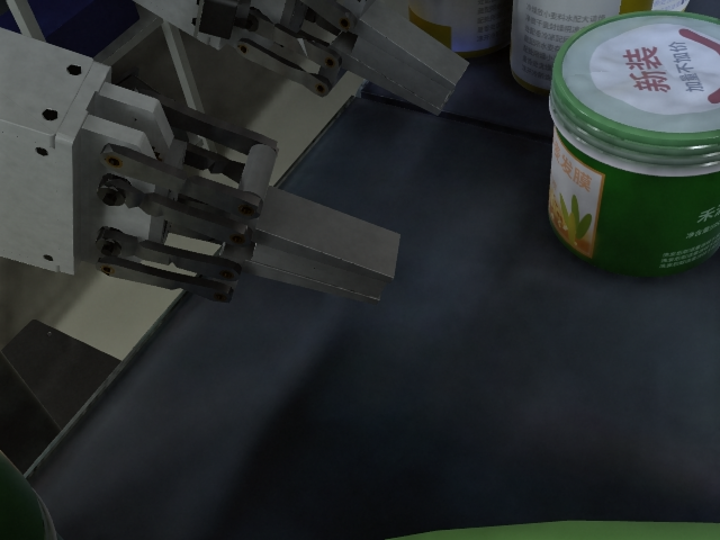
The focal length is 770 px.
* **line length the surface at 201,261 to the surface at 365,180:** 16 centimeters
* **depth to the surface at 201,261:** 31 centimeters
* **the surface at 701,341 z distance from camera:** 35 centimeters
